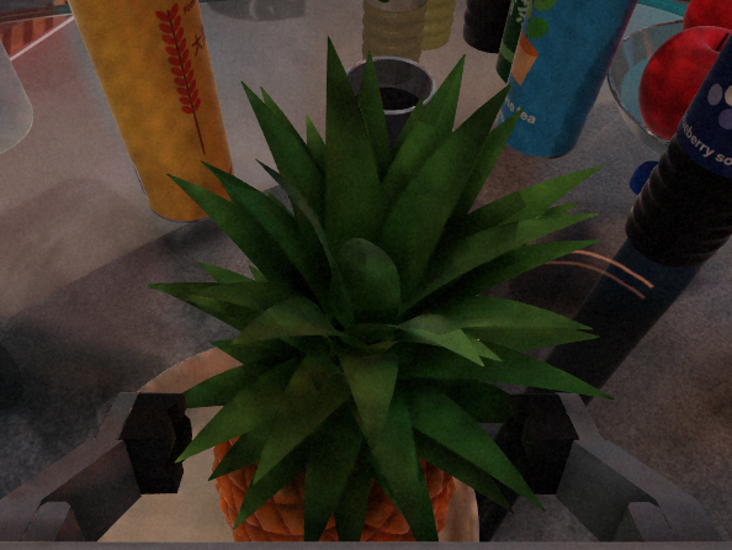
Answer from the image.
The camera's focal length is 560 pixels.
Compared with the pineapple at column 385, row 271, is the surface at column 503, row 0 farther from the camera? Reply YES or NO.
YES.

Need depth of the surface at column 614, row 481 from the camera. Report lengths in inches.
I'd estimate 4.3 inches.

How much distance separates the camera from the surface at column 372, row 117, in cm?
That's 13.5 centimeters.

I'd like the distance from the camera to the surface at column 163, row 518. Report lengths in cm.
26.6 centimeters, roughly.

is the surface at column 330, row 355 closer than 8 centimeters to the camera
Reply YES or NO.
NO.

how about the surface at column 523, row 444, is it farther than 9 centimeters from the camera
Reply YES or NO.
YES.

